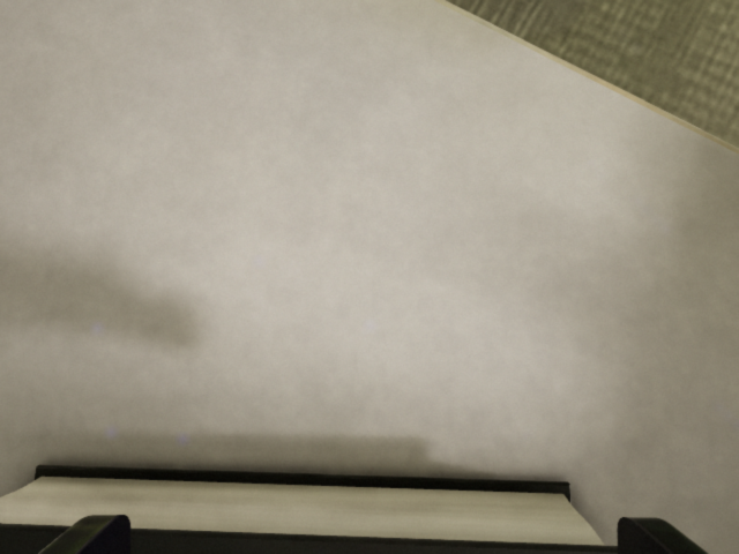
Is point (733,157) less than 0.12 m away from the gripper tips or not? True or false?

False

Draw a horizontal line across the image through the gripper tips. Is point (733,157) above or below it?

Above

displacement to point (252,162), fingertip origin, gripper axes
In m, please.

0.062 m left, 0.114 m up and 0.104 m forward

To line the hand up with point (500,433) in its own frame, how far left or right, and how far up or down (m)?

0.058 m right and 0.017 m down

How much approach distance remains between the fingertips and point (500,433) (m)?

0.084 m

